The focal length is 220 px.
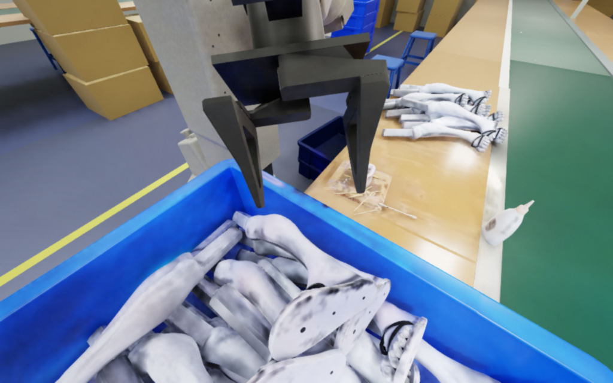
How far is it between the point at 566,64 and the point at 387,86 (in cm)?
180.6

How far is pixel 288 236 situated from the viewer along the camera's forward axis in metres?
0.245

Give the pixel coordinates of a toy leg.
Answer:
[174, 286]

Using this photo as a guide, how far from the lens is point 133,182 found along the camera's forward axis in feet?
4.979

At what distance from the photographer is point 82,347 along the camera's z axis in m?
0.271

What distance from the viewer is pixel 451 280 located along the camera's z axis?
22.3cm

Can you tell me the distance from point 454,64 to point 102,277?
154.3 centimetres

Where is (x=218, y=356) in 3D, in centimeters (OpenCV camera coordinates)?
(-8.9, 16.7, 21.8)

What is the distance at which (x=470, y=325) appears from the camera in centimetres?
21.9

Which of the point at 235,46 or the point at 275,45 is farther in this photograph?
the point at 235,46

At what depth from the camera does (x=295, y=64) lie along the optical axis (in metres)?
0.138

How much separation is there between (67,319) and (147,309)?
0.110 meters

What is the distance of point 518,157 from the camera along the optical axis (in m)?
0.608

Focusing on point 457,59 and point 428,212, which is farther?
point 457,59

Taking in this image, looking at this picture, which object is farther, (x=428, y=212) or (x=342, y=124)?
(x=342, y=124)

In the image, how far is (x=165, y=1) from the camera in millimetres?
324

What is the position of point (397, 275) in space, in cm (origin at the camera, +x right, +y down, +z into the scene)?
(10.4, 9.6, 24.6)

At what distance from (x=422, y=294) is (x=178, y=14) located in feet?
1.664
